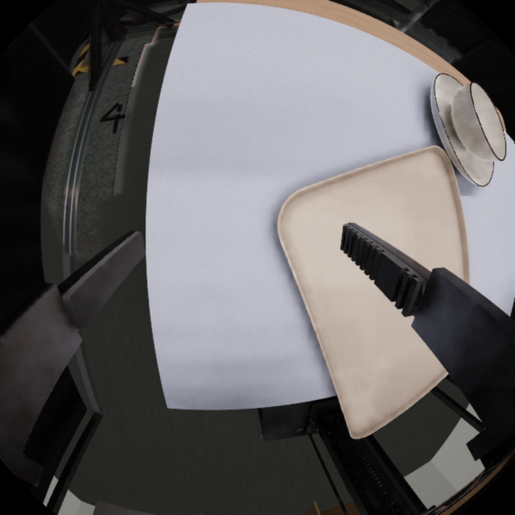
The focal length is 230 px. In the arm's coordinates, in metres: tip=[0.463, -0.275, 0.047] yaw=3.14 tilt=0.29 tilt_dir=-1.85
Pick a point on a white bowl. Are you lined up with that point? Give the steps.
White bowl: pixel (485, 142)
Going straight down, the gripper lands at: (233, 231)
Offset right in the image ≈ 0.297 m
Offset up in the image ≈ 0.116 m
Image right, in the arm's axes = (cos(yaw), sin(yaw)) = (cos(3.14), sin(3.14)) = (-1.000, 0.002)
Image up, in the arm's axes = (-sin(yaw), cos(yaw)) = (-0.002, -1.000)
Move = offset right × image right + offset up × image up = 0.297 × (-1.000, 0.002) + 0.116 × (-0.002, -1.000) = (-0.297, -0.115) m
Goal = tip + move = (0.463, -0.275) + (-0.297, -0.115) = (0.166, -0.390) m
Length of the move = √((-0.297)² + (-0.115)²) = 0.318 m
Lined up (within 0.02 m)? 0.318 ≥ 0.02, so no
